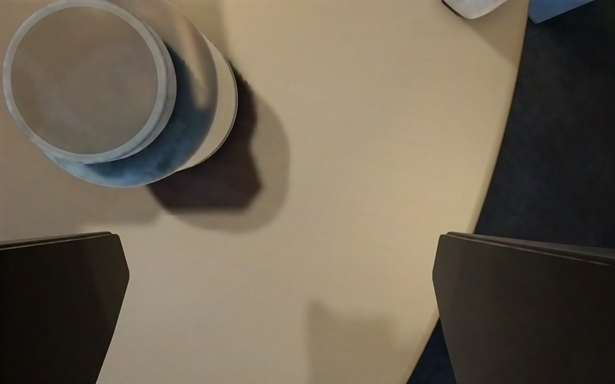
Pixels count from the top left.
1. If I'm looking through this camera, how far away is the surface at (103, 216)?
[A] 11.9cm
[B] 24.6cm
B
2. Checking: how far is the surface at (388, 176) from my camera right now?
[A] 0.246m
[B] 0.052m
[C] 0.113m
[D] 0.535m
A
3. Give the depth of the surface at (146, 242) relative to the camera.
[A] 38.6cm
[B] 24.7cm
B
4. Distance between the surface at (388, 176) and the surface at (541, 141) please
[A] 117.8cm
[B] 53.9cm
A
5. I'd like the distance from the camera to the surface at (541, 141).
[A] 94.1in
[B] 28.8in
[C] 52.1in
C
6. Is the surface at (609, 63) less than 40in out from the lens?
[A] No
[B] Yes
A
